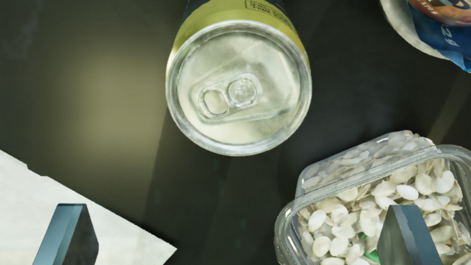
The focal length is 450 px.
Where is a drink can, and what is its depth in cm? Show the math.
Location: (244, 69)
Edge pixels: (165, 78), (311, 78)
Apparent size = 311 - 165 = 146 px
Actual size ≈ 5.3 cm
Distance from the camera = focal length · actual size / apparent size = 450 · 5.3 / 146 = 16.3 cm
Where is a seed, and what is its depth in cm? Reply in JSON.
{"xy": [323, 248], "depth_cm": 32.4}
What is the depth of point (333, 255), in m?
0.329
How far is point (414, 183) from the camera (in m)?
0.301
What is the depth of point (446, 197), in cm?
30.8
